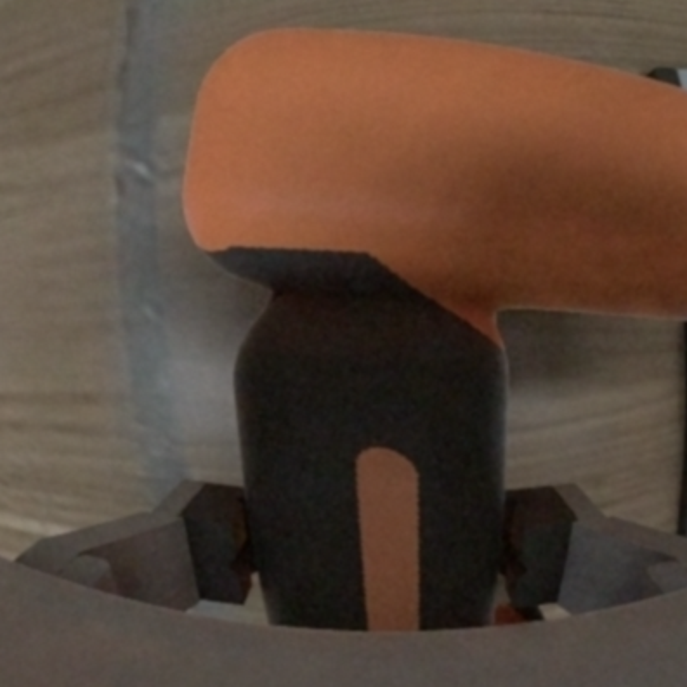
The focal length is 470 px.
Camera distance of the spot at pixel (620,377), in inches? Answer in a sentence.

The z-distance from the camera to the spot at pixel (620,377) is 6.0 inches.

Can you measure the spot at pixel (557,16) to the spot at pixel (222,328), in inches? Answer in a sentence.

distance from the spot at pixel (557,16) to the spot at pixel (222,328) is roughly 6.8 inches

Tell me by how much the spot at pixel (222,328) is farther from the camera than the spot at pixel (255,467). (in inches) Answer in a sentence.

The front-to-back separation from the spot at pixel (255,467) back to the spot at pixel (222,328) is 3.7 inches.

Estimate the real-world distance between the spot at pixel (398,436) and the spot at pixel (255,467). (in inches) Answer in a sentence.

Between the spot at pixel (398,436) and the spot at pixel (255,467), the distance is 0.9 inches.

What's the camera depth reading for the spot at pixel (177,418), in inches? Answer in a sentence.

The spot at pixel (177,418) lies at roughly 6.6 inches from the camera.

How far do you reckon the spot at pixel (106,235) is from the spot at pixel (620,377), in inches? Answer in a sentence.

The segment joining the spot at pixel (106,235) and the spot at pixel (620,377) has a length of 7.9 inches.

